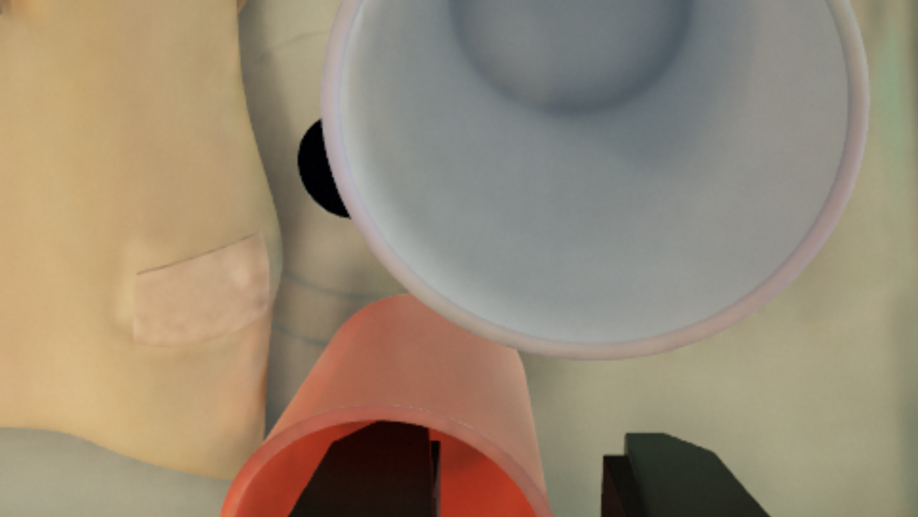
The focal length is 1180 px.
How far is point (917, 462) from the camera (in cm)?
18.8
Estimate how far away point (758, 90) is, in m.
0.14
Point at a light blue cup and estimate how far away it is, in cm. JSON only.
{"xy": [541, 44], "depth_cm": 17.4}
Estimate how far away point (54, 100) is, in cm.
16.7
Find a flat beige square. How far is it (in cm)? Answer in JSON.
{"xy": [33, 252], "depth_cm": 17.5}
